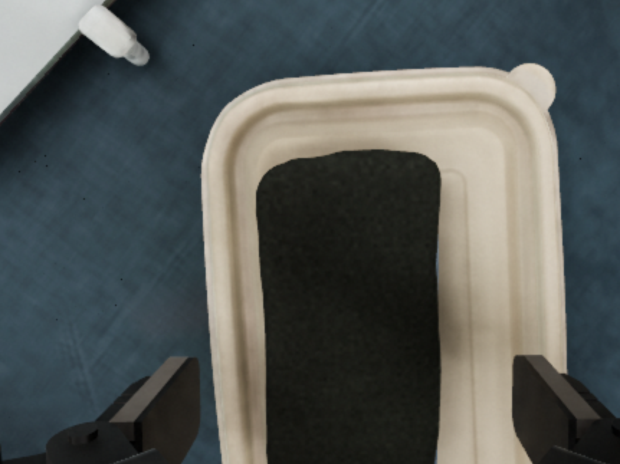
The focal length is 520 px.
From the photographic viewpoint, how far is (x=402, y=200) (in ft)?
0.495

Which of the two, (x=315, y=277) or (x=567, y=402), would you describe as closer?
(x=567, y=402)

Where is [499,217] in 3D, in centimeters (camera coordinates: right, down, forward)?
(6.6, -0.5, 17.5)

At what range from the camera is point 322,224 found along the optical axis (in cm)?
15.6

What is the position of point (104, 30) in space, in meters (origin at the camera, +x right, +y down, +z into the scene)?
(-0.078, -0.077, 0.201)

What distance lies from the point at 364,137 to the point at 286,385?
0.275 ft

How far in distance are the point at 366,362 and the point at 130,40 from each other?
151 mm

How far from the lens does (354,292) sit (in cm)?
16.0

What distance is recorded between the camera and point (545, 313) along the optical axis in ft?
0.590

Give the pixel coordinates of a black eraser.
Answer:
(328, 214)

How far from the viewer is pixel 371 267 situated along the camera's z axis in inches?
6.20

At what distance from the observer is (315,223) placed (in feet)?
0.512

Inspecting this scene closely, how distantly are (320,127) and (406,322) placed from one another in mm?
71

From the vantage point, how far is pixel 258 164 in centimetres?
17.8

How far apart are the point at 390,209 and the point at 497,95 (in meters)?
0.059

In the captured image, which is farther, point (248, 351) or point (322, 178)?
point (248, 351)

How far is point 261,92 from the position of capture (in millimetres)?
176

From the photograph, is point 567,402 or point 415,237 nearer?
point 567,402
